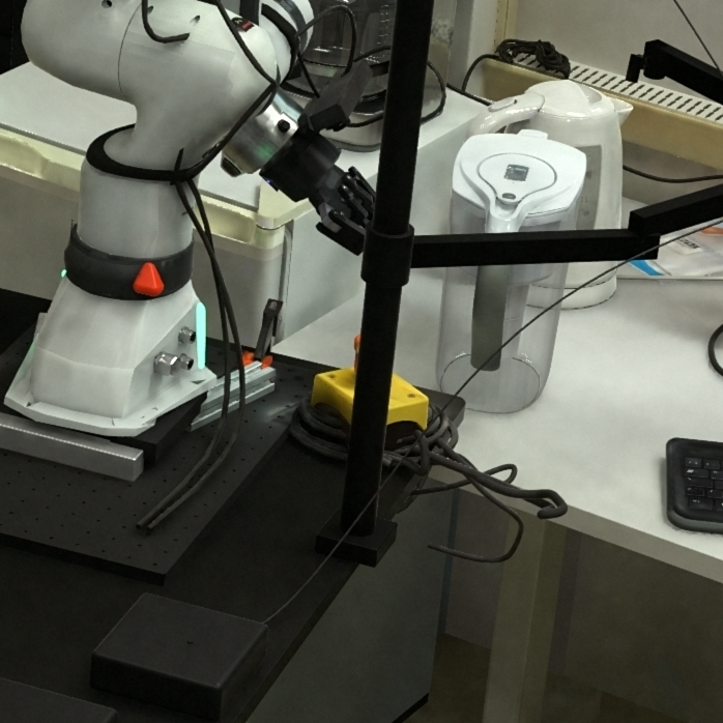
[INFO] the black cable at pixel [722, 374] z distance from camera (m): 4.0
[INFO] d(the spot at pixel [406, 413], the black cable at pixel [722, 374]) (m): 0.6
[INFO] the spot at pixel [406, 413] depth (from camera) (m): 3.5
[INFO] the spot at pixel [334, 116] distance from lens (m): 3.6
